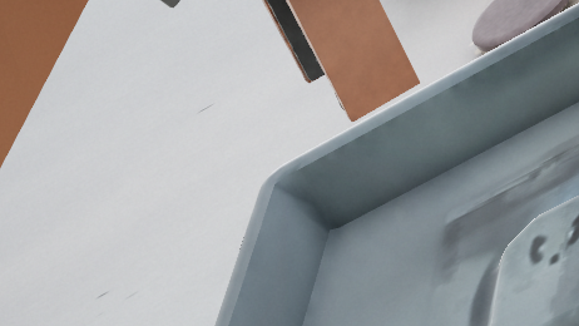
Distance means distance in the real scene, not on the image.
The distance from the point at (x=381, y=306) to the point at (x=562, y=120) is 9.9 centimetres.
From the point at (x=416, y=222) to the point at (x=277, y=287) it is 5.8 centimetres.
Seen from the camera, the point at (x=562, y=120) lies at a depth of 100.0 centimetres.
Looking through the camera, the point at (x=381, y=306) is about 97.7 centimetres away.
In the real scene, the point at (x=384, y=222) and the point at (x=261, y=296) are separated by 6.3 centimetres, point to point.
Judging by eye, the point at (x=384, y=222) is 103.2 centimetres from the camera.
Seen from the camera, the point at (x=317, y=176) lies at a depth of 105.0 centimetres.
